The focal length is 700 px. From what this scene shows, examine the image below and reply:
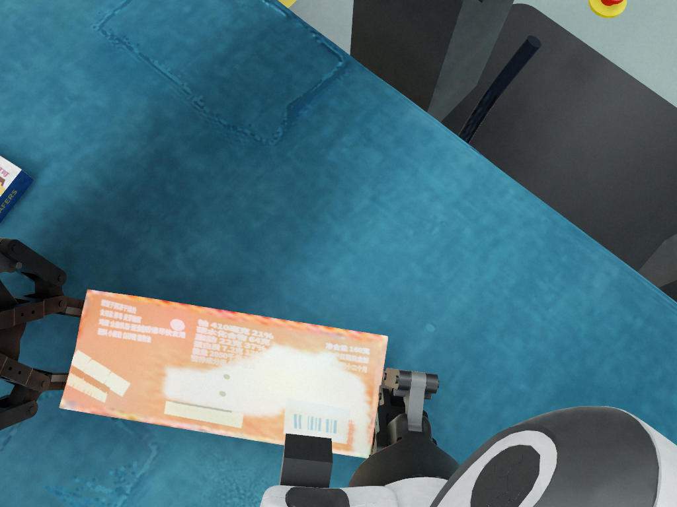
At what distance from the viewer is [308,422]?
50.2 cm

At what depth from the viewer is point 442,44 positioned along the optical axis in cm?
77.4

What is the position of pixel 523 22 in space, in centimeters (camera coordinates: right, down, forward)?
(36.6, -45.7, 137.7)

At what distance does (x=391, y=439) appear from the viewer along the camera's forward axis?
42.9cm

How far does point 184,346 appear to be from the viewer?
20.10 inches

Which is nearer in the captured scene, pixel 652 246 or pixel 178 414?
pixel 178 414

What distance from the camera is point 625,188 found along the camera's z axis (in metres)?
1.297

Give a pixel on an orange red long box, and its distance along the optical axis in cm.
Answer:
[141,341], 51.0 cm

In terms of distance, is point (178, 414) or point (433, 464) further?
point (178, 414)

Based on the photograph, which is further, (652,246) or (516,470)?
(652,246)

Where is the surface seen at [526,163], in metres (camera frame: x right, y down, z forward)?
(0.353, -0.169, 1.305)

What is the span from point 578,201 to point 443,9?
2.225 ft

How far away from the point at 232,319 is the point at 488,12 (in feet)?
1.645

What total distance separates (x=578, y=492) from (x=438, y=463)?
0.553 feet

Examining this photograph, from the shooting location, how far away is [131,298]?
1.696 ft

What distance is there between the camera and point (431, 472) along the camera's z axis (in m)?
0.373

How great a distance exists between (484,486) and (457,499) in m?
0.014

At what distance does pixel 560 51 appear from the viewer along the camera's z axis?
53.67 inches
